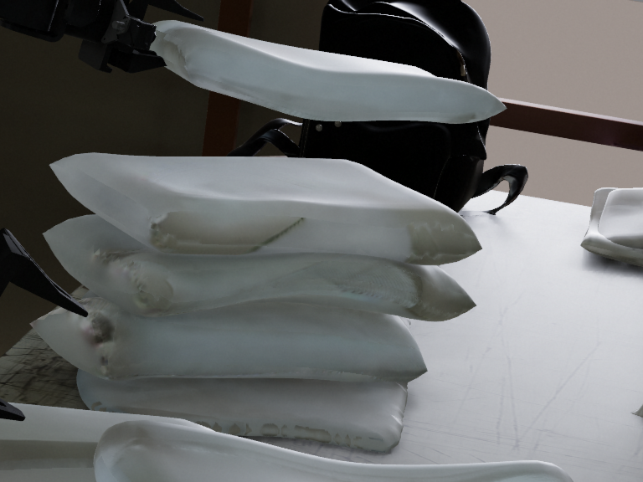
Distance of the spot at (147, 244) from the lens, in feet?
Approx. 9.4 feet
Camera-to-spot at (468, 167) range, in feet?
Approx. 12.1 feet
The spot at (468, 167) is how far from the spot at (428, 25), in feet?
Approx. 0.6 feet
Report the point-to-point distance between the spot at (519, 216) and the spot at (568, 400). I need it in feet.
Approx. 2.4 feet
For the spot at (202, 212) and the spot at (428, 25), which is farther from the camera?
The spot at (428, 25)
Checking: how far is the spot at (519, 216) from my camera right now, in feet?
Approx. 12.5 feet
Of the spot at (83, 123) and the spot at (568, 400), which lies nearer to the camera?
The spot at (568, 400)
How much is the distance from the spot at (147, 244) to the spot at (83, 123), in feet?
Approx. 6.4 feet
